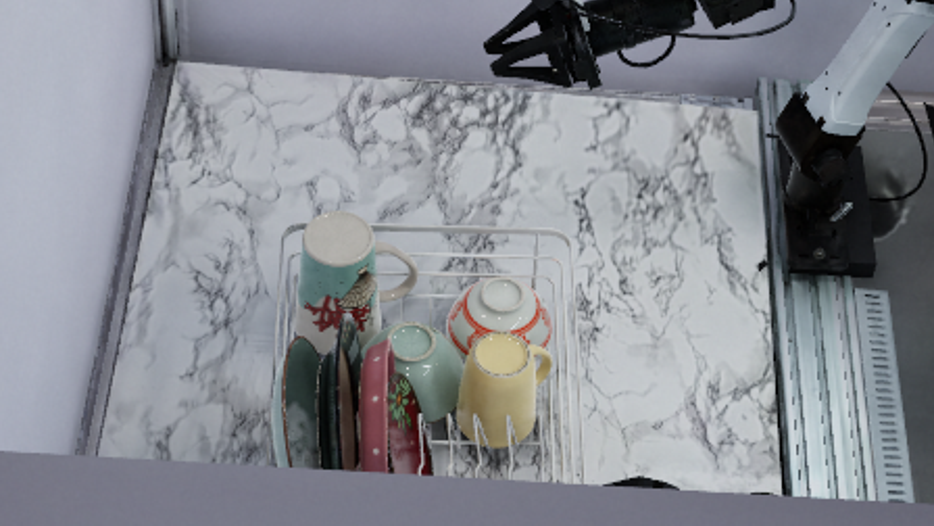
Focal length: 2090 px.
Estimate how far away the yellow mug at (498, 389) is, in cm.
219.7
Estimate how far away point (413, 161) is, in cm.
244.6
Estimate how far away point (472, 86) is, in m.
2.538
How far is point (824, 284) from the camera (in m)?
2.367
